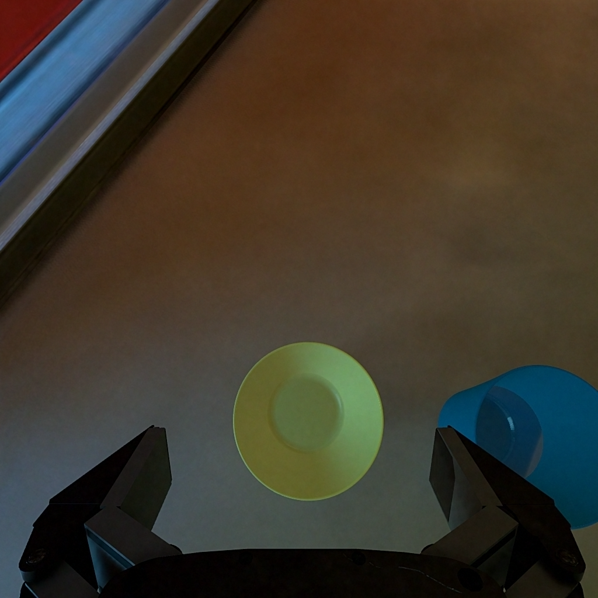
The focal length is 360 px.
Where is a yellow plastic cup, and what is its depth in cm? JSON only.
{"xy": [289, 406], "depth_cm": 26.9}
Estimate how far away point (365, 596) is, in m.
0.07
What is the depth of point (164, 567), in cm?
7.5
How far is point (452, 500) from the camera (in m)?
0.12
